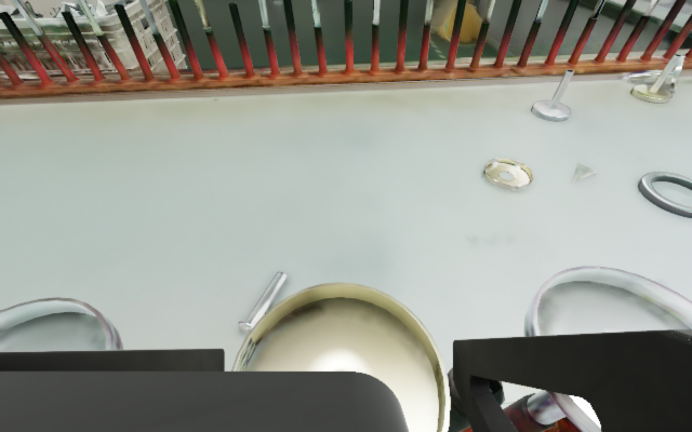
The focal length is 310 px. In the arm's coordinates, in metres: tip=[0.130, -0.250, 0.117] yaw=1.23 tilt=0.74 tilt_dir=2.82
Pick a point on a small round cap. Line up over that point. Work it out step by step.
Small round cap: pixel (526, 180)
Spot straight below the gripper: (343, 410)
Offset right in the image: about 0.256 m
Offset up in the image: about 0.308 m
Image right, in the arm's axes = (cos(yaw), sin(yaw)) = (cos(1.23), sin(1.23)) = (0.334, 0.942)
Image up, in the arm's axes = (-sin(yaw), cos(yaw)) = (-0.942, 0.334)
Move = offset right * image right + offset up * image up = 0.256 * (0.334, 0.942) + 0.308 * (-0.942, 0.334) = (-0.205, 0.344) m
New position = tip + move = (0.130, -0.250) + (-0.205, 0.344) = (-0.075, 0.094) m
Distance to move = sqrt((-0.205)^2 + 0.344^2) = 0.400 m
Already lined up (within 0.02 m)? 0.400 >= 0.02, so no
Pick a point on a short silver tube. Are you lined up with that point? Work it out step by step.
Short silver tube: pixel (282, 277)
Spot straight below the gripper: (343, 410)
Offset right in the image: about -0.068 m
Offset up in the image: about 0.145 m
Image right, in the arm's axes = (cos(yaw), sin(yaw)) = (cos(1.23), sin(1.23)) = (0.334, 0.942)
Image up, in the arm's axes = (-sin(yaw), cos(yaw)) = (-0.942, 0.334)
Move = offset right * image right + offset up * image up = -0.068 * (0.334, 0.942) + 0.145 * (-0.942, 0.334) = (-0.159, -0.016) m
New position = tip + move = (0.130, -0.250) + (-0.159, -0.016) = (-0.029, -0.266) m
Distance to move = sqrt((-0.159)^2 + (-0.016)^2) = 0.160 m
Lined up (within 0.02 m)? 0.160 >= 0.02, so no
